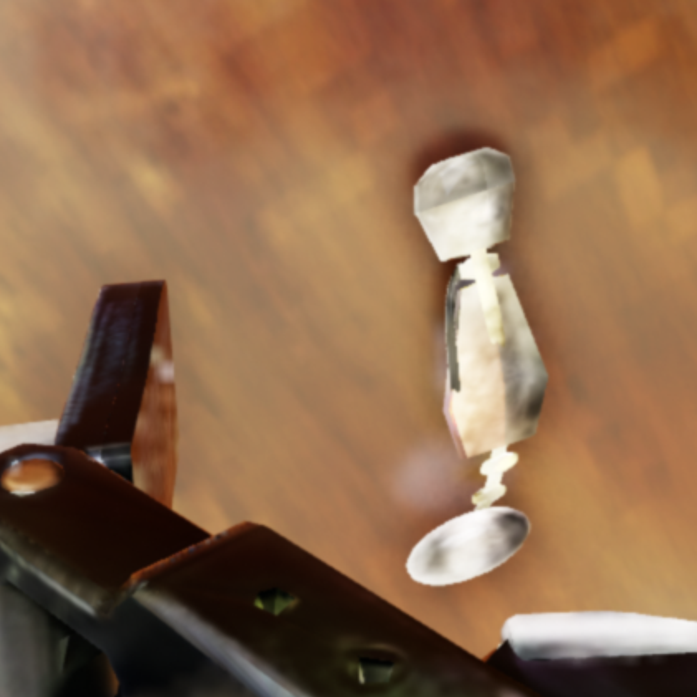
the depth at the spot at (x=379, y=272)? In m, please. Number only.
0.209

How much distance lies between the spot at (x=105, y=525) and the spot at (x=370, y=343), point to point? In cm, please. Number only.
10.7

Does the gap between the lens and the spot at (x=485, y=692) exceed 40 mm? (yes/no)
Yes

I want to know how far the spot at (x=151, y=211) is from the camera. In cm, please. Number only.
20.4

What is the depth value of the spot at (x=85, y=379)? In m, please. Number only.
0.138

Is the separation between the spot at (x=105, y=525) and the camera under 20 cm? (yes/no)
Yes

